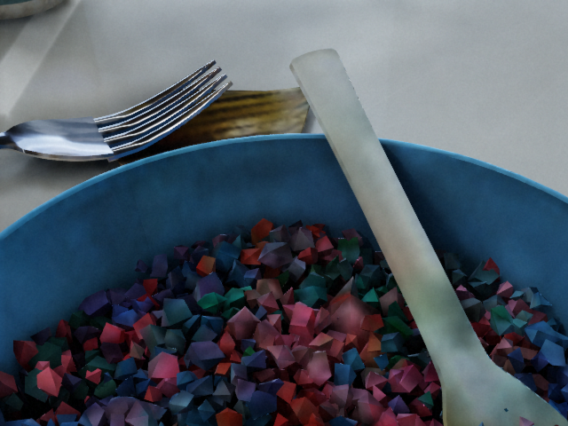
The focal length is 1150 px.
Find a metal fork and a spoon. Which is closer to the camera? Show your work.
Metal fork: pixel (69, 145), depth ≈ 38.4 cm
Spoon: pixel (419, 264), depth ≈ 26.9 cm
Compare the depths: 26.9 < 38.4
Closer to the camera: spoon
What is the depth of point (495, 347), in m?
0.28
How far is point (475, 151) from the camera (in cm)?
40.4
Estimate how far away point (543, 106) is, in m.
0.43
